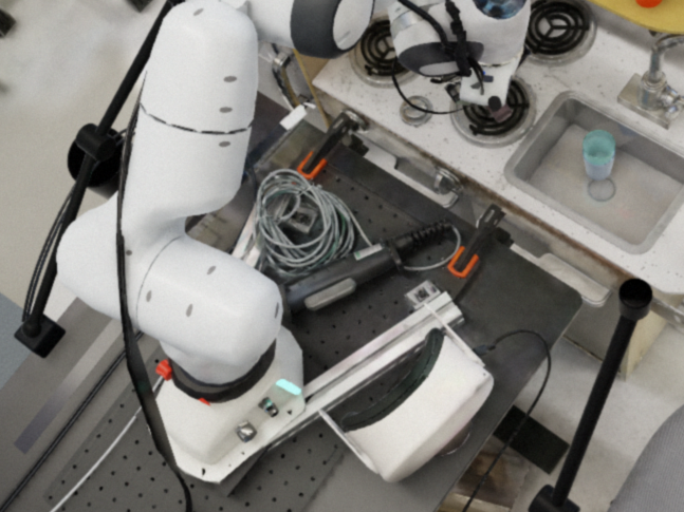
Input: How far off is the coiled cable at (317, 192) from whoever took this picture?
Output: 1.58 m.
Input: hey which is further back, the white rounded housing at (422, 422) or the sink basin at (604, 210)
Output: The sink basin.
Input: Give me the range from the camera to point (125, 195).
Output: 1.14 m.
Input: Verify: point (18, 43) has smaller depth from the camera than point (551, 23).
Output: No.
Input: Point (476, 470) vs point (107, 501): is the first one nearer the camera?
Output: No.
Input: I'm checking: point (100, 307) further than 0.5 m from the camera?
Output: Yes.
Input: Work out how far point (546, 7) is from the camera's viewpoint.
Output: 1.83 m.
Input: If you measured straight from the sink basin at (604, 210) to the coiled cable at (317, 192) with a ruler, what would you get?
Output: 0.48 m.
